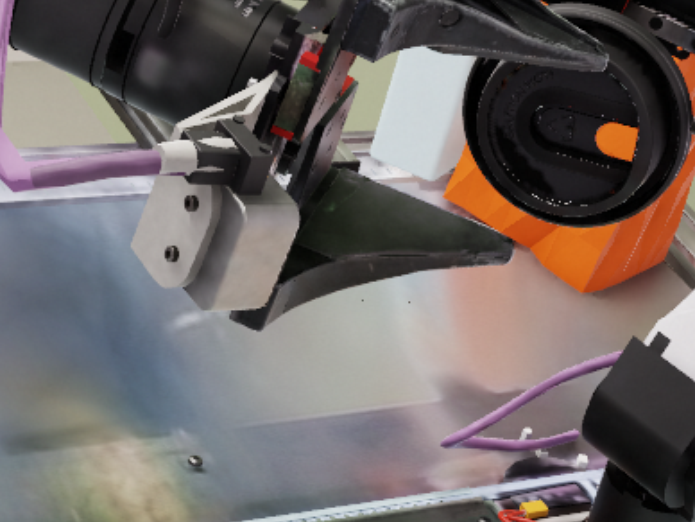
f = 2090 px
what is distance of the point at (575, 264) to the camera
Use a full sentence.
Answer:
From the lens, the point at (575, 264) is about 1.58 m away.
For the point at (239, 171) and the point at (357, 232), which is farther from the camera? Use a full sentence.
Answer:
Seen from the camera, of the point at (239, 171) and the point at (357, 232) the further one is the point at (357, 232).
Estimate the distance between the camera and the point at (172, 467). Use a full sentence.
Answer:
The picture puts the point at (172, 467) at a depth of 1.28 m.
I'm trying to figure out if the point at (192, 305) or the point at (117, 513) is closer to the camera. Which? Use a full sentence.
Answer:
Measured from the camera, the closer of the point at (192, 305) and the point at (117, 513) is the point at (117, 513).
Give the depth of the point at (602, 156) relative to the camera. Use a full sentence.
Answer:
Along the camera's viewing axis, the point at (602, 156) is 0.81 m out.
